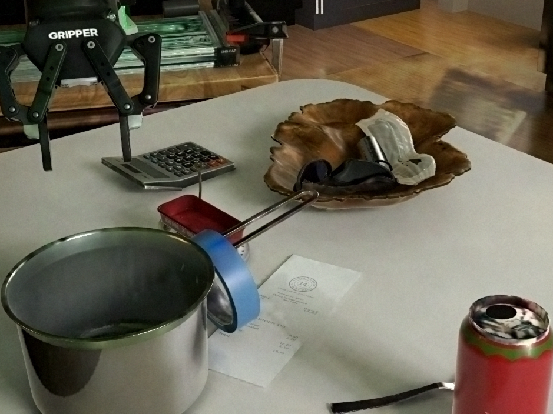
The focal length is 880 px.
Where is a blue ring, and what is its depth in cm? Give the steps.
Pixel: (248, 305)
Opposite edges: (215, 231), (238, 329)
Size in the image = sqrt((238 - 215)^2 + (329 - 231)^2) = 101 px
Real size: about 8.8 cm
Depth = focal length * real size / size in the image = 880 * 8.8 / 101 = 76.7 cm
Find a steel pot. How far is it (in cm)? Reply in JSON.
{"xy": [83, 297], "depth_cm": 80.1}
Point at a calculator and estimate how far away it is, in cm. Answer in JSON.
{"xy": [179, 168], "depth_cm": 111.7}
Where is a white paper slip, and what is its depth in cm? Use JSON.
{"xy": [288, 321], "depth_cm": 82.7}
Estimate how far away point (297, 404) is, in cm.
72.3
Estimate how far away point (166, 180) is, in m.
1.08
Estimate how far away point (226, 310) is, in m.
0.81
